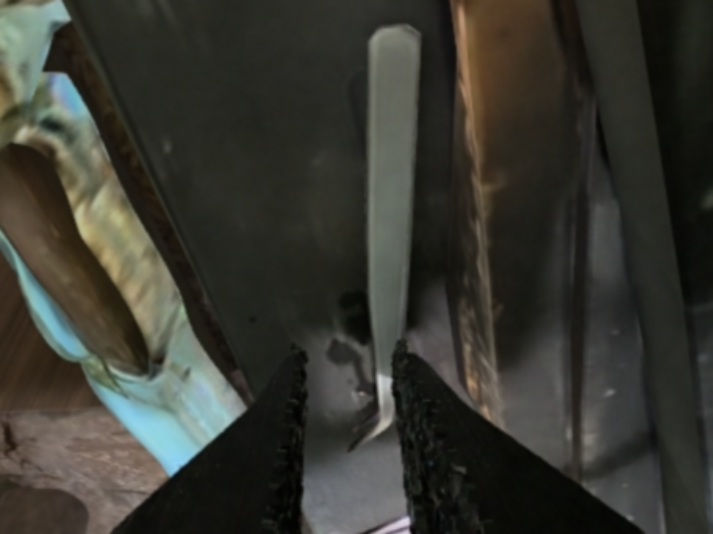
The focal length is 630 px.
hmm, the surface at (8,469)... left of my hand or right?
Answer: left
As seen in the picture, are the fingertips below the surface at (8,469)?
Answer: no
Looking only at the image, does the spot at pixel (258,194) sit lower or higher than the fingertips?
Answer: higher
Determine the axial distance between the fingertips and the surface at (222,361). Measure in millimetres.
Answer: 106 millimeters
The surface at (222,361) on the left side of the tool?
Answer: yes
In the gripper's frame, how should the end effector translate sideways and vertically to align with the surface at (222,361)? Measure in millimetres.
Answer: 52 millimeters left; 88 millimeters down
